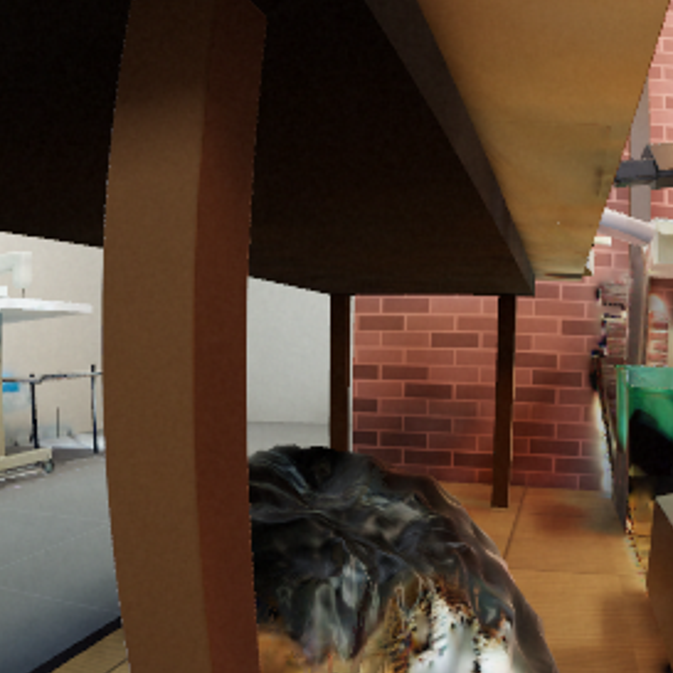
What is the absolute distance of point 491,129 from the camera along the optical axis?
77.1cm

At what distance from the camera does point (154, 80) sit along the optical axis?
13.09 inches

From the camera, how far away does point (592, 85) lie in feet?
1.959

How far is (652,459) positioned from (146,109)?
175.1 centimetres

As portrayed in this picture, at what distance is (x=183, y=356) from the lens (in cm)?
31.9

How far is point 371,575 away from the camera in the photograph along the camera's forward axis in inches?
20.20

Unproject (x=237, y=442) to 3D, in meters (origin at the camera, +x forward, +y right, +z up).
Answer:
(0.360, -0.055, -0.057)

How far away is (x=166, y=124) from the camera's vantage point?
32.8cm

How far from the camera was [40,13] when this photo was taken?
0.347 m

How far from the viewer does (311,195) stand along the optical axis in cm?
87.2

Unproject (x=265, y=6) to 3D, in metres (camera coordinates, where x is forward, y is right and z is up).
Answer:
(0.366, -0.049, 0.200)

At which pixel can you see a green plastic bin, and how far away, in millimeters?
[664, 407], 1692 millimeters

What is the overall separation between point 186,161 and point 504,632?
15.58 inches
